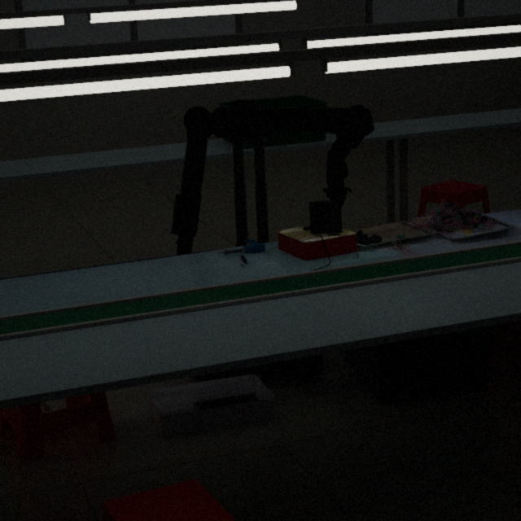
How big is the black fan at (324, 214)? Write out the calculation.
Real span: about 12.9 cm
Endpoints: (324, 201), (326, 233)
Apparent span = sqrt((326 - 324)^2 + (233 - 201)^2) = 32 px
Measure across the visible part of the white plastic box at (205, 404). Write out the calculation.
Real span: about 51.0 cm
Endpoints: (151, 413), (273, 395)
Apparent span = sqrt((273 - 151)^2 + (413 - 395)^2) = 123 px
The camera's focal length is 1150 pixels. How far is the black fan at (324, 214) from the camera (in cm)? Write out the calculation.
Depth = focal length * real span / apparent span = 1150 * 12.9 / 32 = 463.6 cm
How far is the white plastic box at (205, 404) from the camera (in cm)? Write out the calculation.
Depth = focal length * real span / apparent span = 1150 * 51.0 / 123 = 476.8 cm
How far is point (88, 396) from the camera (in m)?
4.83
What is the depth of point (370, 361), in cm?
490.4
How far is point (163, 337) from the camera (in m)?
3.51
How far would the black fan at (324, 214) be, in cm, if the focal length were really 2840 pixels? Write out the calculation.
Depth = focal length * real span / apparent span = 2840 * 12.9 / 32 = 1144.9 cm
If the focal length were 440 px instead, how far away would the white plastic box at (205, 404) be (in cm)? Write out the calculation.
Depth = focal length * real span / apparent span = 440 * 51.0 / 123 = 182.4 cm
